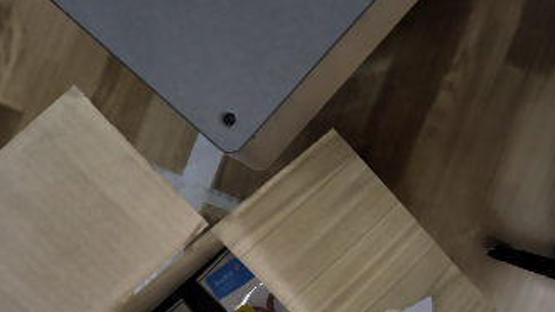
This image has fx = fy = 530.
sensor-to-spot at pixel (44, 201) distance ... 38 centimeters.
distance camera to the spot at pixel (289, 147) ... 78 centimeters.
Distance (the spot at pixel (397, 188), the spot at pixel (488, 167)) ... 14 centimeters.
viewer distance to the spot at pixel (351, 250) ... 40 centimeters.
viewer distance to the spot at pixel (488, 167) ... 75 centimeters.
